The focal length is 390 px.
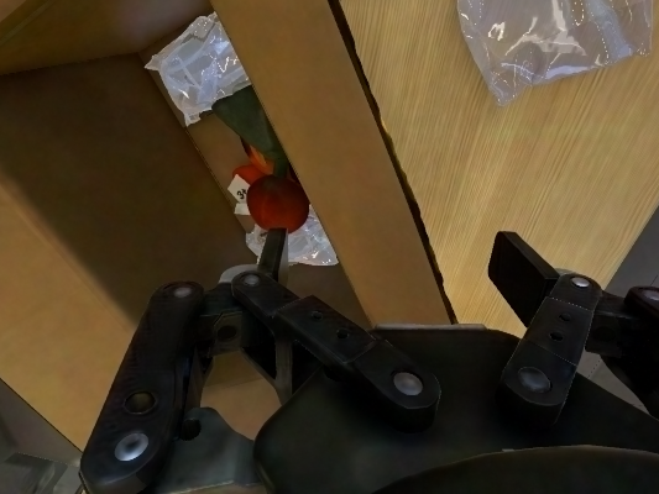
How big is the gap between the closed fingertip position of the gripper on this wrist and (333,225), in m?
0.097

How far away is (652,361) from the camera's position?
10.4 centimetres

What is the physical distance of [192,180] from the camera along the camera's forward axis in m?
0.507

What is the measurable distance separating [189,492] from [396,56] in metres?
0.483

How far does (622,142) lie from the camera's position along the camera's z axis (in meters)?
0.471

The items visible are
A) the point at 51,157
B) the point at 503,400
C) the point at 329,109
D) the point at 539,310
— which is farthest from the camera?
the point at 51,157

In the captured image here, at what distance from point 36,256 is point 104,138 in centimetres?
14.0

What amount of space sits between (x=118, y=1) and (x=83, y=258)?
20.4 cm

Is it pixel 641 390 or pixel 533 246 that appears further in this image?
pixel 533 246

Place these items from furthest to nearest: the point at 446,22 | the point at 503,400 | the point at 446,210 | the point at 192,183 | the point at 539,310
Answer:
the point at 446,210, the point at 192,183, the point at 446,22, the point at 539,310, the point at 503,400

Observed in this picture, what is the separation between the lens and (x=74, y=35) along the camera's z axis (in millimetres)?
311

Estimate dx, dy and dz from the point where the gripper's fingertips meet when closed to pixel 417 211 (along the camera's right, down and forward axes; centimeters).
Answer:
(1.9, -1.3, 2.1)

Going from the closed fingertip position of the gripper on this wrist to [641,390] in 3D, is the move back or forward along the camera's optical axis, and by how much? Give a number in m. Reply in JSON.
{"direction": "back", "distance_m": 0.065}

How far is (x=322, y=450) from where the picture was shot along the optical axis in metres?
0.069

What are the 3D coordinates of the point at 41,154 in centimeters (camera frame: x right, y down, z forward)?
(-23.7, -7.6, 32.3)

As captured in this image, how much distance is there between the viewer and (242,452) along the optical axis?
74 mm

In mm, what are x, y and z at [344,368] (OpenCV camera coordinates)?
(3, 25, 80)

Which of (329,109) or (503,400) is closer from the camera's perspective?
(503,400)

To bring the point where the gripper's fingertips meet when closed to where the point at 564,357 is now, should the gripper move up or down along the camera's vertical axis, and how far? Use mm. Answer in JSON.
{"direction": "down", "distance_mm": 29}

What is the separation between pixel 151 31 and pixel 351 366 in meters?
0.472

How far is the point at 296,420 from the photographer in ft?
0.245

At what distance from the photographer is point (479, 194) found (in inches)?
20.74

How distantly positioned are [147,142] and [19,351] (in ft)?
0.808

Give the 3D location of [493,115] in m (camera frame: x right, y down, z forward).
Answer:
(0.204, -0.163, 0.475)

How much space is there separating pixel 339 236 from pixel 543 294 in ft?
0.519

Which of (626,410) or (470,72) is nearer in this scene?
(626,410)

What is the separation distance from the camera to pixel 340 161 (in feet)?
0.713
